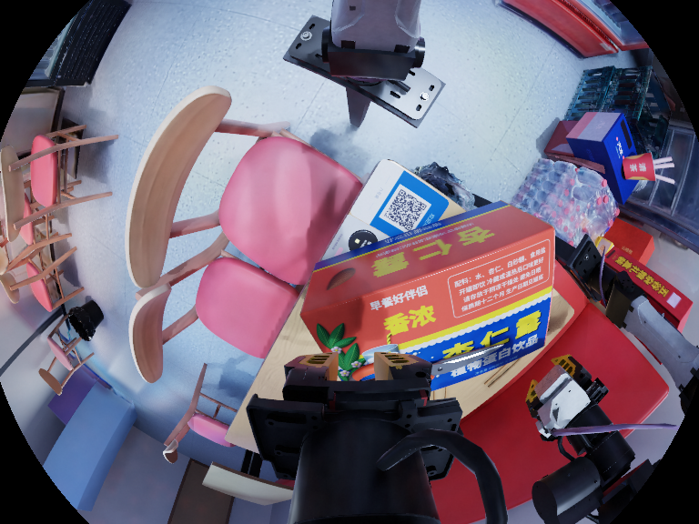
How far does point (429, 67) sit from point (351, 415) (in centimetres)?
119.9

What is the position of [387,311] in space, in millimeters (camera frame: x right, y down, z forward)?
(42, 55, 277)

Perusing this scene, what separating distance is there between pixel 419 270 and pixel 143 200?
0.484 m

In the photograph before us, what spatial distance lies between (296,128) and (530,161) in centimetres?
112.1

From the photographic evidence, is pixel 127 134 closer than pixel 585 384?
No

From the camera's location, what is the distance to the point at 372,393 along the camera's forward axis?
4.12 inches

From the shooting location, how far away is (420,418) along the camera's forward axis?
93mm

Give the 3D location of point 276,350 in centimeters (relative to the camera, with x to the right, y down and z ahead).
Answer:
(-15.3, 18.6, 49.6)

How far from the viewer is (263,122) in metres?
0.941

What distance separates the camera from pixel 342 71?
17.5cm

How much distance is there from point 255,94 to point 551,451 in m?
1.990

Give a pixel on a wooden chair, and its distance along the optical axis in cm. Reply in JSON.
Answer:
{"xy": [238, 289], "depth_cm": 78.5}

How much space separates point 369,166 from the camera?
40.40 inches

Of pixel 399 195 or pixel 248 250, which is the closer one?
pixel 399 195

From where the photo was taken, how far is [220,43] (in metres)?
0.753

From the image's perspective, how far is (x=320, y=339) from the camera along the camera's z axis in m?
0.297

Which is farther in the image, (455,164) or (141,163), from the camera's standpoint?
(455,164)

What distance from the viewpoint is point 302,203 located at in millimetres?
661
